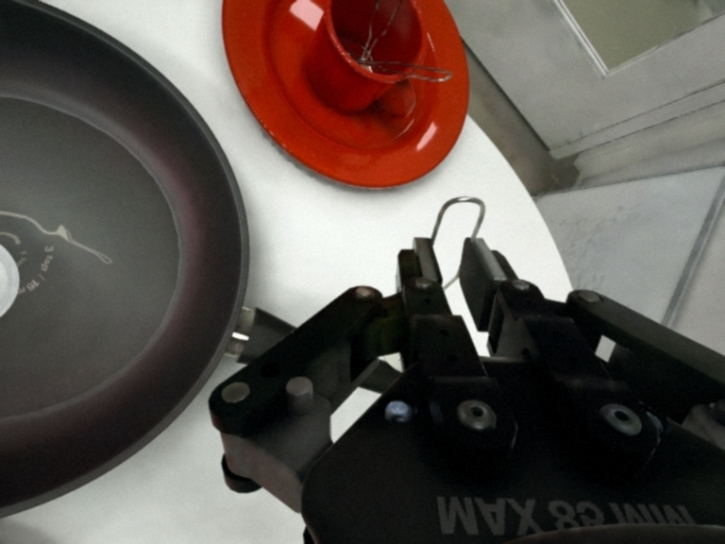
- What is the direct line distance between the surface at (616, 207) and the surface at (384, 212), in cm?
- 110.4 centimetres
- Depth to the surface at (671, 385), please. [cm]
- 9.7 centimetres
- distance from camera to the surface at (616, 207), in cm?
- 121.7 centimetres
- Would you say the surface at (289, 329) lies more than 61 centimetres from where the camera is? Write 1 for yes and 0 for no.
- 0
